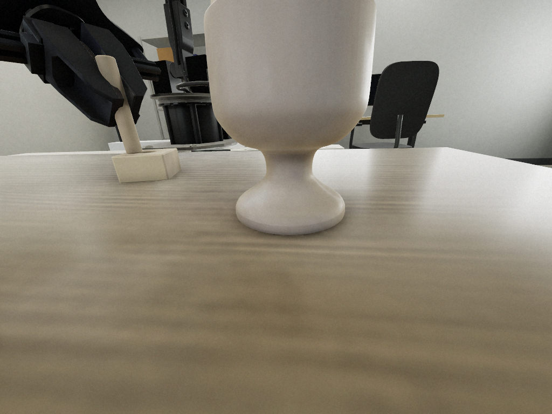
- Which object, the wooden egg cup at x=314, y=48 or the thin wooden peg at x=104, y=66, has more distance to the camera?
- Farther: the thin wooden peg
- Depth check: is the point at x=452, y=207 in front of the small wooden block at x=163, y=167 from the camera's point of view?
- yes
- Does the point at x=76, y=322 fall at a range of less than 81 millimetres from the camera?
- yes
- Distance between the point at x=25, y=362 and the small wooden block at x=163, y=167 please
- Roughly 111 millimetres.
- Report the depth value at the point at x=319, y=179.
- The point at x=319, y=179 sits about 120 millimetres away.
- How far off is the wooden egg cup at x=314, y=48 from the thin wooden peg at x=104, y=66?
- The distance is about 127 millimetres.
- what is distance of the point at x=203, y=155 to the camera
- 219 millimetres from the camera.
